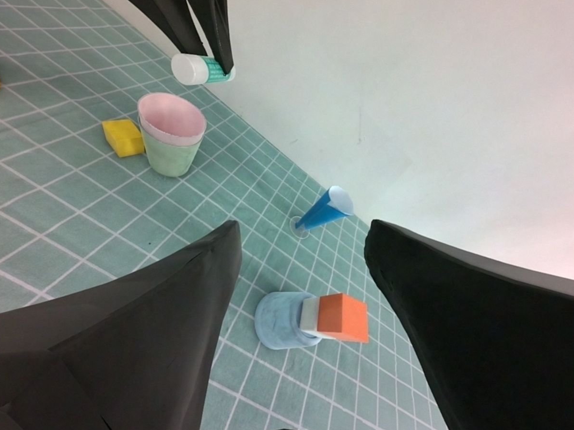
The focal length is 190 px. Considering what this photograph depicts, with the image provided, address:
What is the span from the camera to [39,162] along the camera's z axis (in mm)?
215

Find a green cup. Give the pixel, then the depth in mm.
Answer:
(181, 160), 260 mm

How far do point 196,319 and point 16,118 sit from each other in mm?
396

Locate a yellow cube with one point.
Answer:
[126,140]

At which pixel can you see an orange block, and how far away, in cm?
(349, 315), 18.3 cm

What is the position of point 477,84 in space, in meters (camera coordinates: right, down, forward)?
(0.287, -0.198, 0.291)

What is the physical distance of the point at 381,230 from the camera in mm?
76

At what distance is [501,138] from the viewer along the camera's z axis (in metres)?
0.324

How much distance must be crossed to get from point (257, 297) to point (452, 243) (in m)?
0.515

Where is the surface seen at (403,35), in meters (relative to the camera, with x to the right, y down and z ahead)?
(0.172, -0.270, 0.282)

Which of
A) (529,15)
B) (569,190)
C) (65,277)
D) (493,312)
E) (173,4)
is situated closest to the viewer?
(493,312)

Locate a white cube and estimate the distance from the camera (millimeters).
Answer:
(308, 313), 212 millimeters

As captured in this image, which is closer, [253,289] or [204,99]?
[253,289]

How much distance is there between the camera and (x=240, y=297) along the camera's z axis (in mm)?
274

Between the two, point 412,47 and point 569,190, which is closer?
point 412,47

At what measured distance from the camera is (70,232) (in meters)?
0.203

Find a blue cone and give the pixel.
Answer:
(339, 204)

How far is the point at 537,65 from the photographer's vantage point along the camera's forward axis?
26.1 centimetres

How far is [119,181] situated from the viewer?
0.831ft

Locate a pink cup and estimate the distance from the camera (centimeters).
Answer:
[158,109], 24.6 centimeters

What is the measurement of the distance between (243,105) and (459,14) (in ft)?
1.259

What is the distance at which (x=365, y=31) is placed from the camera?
29.2 centimetres

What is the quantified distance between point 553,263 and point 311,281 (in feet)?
1.797
